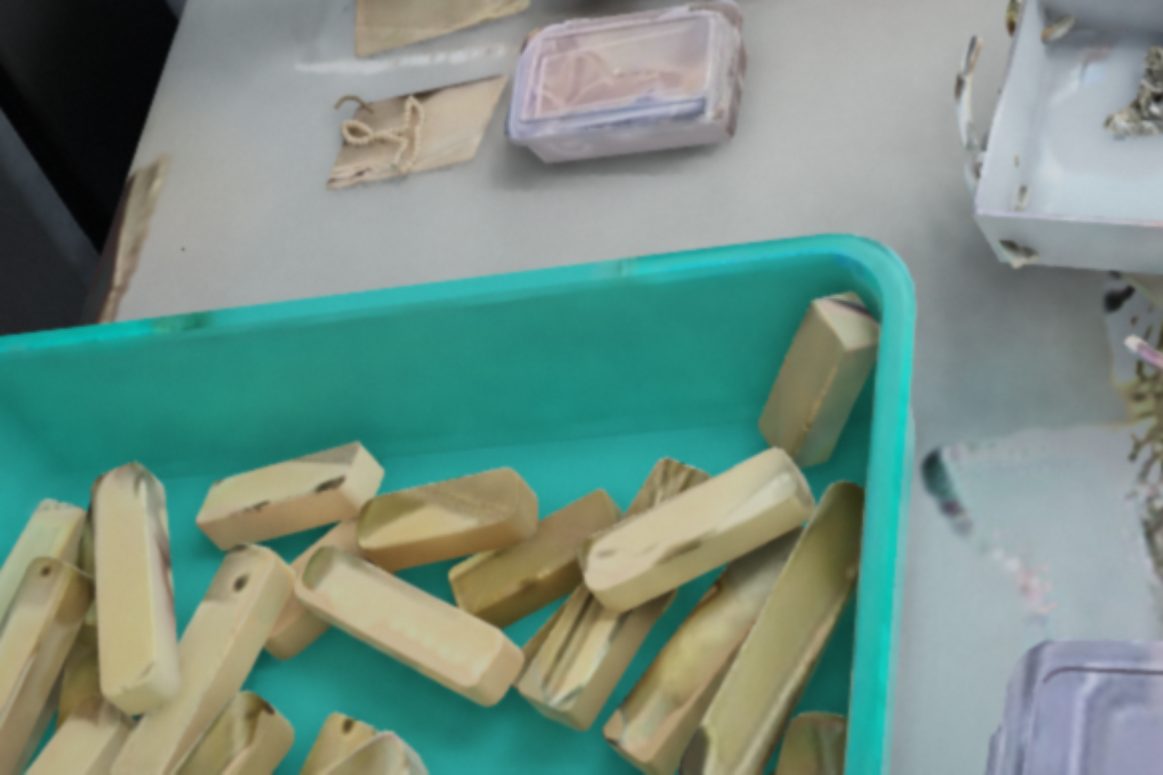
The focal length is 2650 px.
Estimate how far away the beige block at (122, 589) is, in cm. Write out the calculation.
Real size: about 3.2 cm
Opposite edges: (96, 592), (171, 586)
Size in pixels = sqrt((171 - 96)^2 + (592 - 586)^2) = 75 px
Distance = focal length * real size / size in pixels = 2650 * 3.2 / 75 = 113.1 cm
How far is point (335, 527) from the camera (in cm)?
115.0
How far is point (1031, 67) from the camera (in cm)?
103.0
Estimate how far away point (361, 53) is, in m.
1.36
